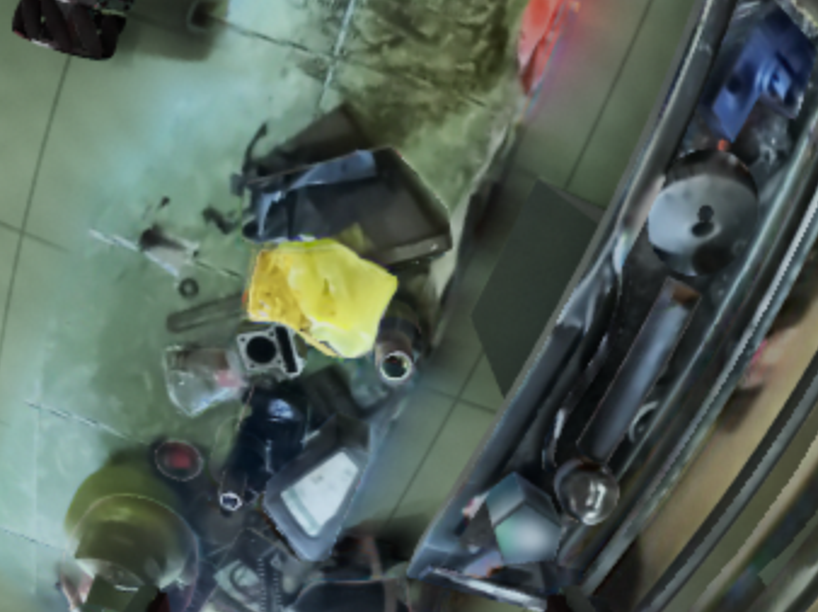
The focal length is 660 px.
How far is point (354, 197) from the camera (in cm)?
94.4
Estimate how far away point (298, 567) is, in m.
1.160
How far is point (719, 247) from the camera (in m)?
0.472
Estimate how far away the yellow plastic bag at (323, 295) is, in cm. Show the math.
Actual size ≈ 19.5 cm
Opposite edges: (256, 264), (377, 320)
Apparent size = √((377 - 256)² + (320 - 264)²) = 133 px
Distance = focal length · actual size / apparent size = 660 · 19.5 / 133 = 96.8 cm
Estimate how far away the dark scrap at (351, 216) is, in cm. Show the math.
Actual size ≈ 27.6 cm
Opposite edges: (252, 243), (435, 195)
Apparent size = √((435 - 252)² + (243 - 195)²) = 189 px
Distance = focal length · actual size / apparent size = 660 · 27.6 / 189 = 96.4 cm
